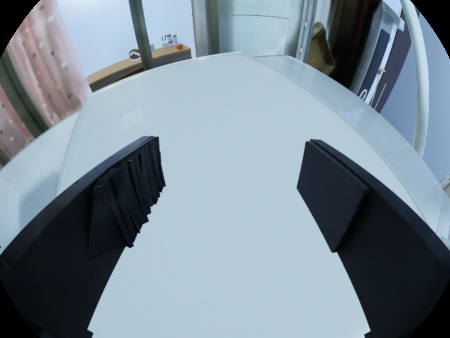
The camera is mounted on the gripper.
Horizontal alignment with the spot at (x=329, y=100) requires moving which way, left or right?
right
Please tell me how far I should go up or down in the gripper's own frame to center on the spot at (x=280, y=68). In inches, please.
3.0 in up
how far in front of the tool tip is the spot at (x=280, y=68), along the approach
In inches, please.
8.4 in
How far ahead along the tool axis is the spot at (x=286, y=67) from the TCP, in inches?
8.9 in
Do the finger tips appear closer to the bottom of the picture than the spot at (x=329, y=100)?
yes
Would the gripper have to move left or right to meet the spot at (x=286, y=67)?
right
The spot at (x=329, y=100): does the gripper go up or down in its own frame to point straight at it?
up
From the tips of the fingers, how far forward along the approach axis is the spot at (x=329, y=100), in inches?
5.3 in
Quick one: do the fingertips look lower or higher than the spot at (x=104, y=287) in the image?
higher
